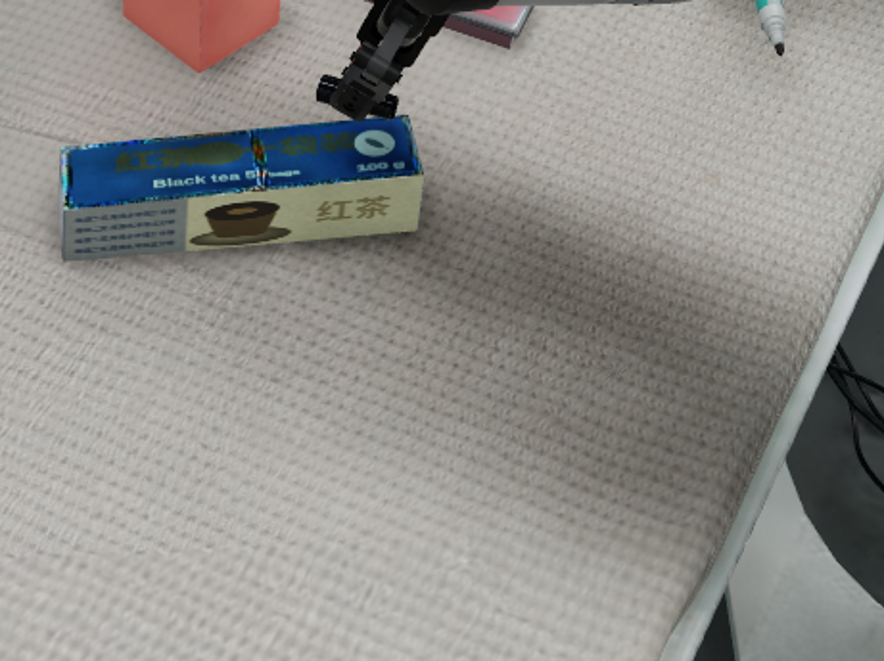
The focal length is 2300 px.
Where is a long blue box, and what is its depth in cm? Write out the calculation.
Location: (234, 205)
Edge pixels: (57, 204), (423, 171)
Apparent size = √((423 - 57)² + (204 - 171)²) = 367 px
Physical size ≈ 21.0 cm
Distance = focal length · physical size / apparent size = 2300 · 21.0 / 367 = 131.6 cm
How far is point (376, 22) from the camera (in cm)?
122.1
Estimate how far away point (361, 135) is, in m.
1.336
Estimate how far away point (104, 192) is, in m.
1.304
